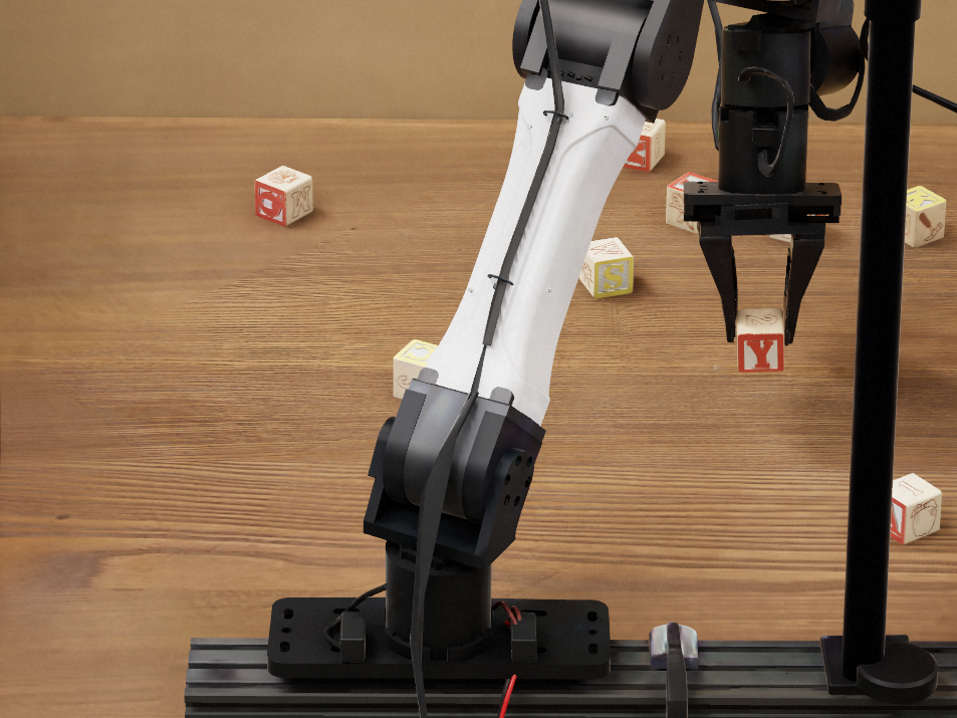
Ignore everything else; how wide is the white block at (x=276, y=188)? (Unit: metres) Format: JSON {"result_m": 0.04}
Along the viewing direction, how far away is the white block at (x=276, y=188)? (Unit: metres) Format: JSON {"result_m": 2.91}
